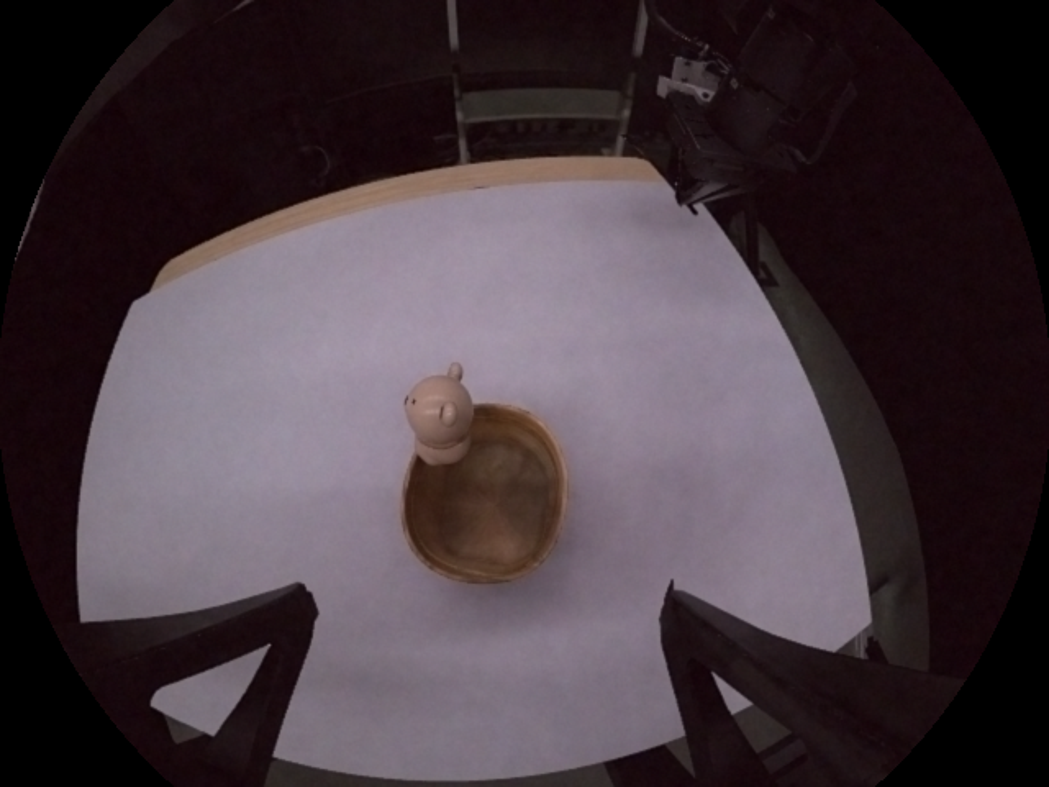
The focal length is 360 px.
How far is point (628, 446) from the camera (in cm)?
22.7
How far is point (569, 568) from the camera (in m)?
0.195
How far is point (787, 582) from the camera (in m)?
0.182
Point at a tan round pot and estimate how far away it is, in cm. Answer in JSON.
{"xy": [502, 528], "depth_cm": 19.5}
